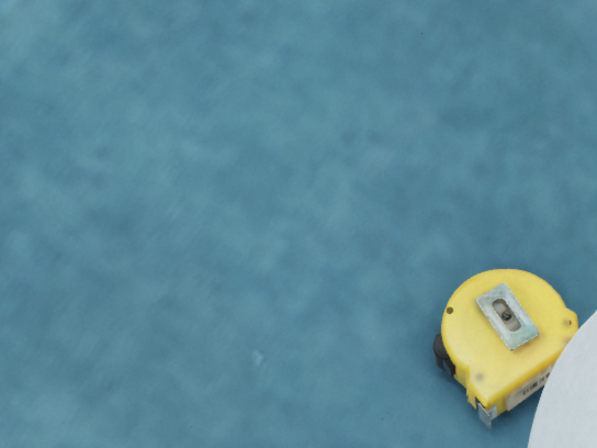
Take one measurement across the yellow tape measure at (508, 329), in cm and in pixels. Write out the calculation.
True size ≈ 6.4 cm
Edges: (453, 375), (555, 291)
Apparent size = √((555 − 453)² + (375 − 291)²) = 132 px
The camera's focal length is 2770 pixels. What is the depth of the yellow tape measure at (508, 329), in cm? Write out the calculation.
Distance = focal length × true size ÷ apparent size = 2770 × 6.4 ÷ 132 = 134.3 cm
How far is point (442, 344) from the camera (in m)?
1.347
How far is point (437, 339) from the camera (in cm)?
134.8
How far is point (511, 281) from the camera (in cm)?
135.4
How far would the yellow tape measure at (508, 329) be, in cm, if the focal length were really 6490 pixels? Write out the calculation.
Distance = focal length × true size ÷ apparent size = 6490 × 6.4 ÷ 132 = 314.7 cm
